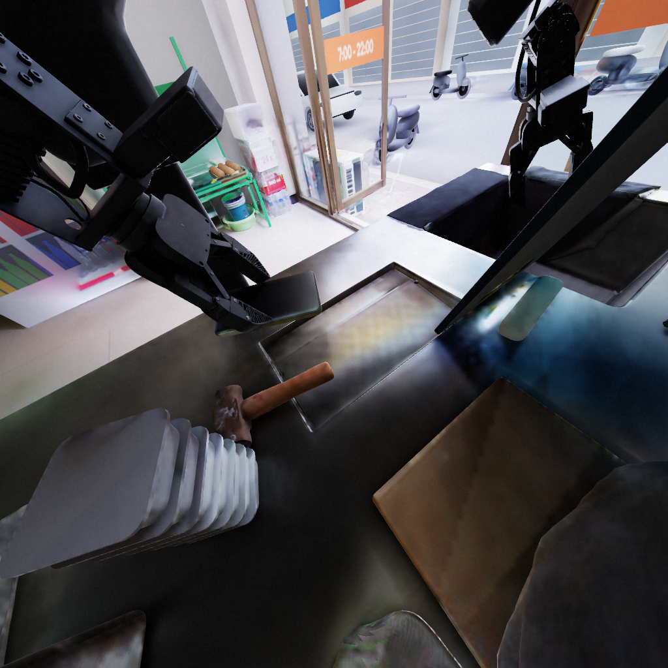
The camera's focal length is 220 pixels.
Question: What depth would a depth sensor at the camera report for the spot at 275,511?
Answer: 22.3 centimeters

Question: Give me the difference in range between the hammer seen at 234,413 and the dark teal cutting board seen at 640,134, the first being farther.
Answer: 14.0 centimeters

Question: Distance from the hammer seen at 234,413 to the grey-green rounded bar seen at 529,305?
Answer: 40.7 centimeters

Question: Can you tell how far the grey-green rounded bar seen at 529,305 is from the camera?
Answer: 30.2 centimeters

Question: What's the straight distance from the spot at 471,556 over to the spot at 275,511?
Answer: 17.3 centimeters

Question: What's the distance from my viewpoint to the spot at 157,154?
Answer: 15.8 centimeters

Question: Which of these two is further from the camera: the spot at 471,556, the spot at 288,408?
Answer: The spot at 288,408

